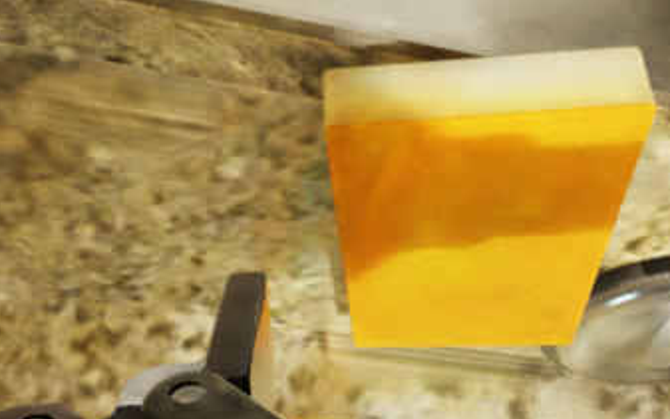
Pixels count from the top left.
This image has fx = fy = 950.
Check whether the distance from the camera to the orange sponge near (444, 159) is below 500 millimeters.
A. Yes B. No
A
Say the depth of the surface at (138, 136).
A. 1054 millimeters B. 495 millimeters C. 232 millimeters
C
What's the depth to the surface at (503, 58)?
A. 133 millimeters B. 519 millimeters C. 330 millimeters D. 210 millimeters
D
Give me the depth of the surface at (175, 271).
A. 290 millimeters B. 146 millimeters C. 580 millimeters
A
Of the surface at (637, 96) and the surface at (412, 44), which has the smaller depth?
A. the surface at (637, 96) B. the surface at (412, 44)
A
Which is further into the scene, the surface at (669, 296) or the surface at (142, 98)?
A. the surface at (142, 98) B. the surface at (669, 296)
B
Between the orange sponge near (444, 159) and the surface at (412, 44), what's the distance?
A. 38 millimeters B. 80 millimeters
A
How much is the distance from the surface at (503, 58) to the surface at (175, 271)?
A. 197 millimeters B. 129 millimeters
B
